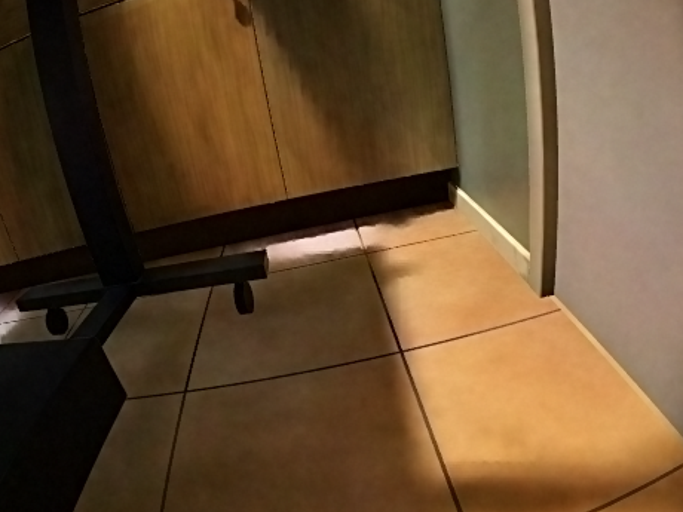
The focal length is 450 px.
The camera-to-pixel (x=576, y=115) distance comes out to 54.3 centimeters.
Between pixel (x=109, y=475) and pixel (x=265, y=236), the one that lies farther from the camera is pixel (x=265, y=236).
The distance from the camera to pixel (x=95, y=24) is 82.9 centimeters.
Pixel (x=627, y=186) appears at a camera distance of 46.9 centimeters.
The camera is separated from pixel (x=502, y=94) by 73.6 centimeters.
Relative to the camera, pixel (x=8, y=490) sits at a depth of 27.1 centimeters.
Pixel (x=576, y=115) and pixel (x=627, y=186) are 13.6 centimeters apart.
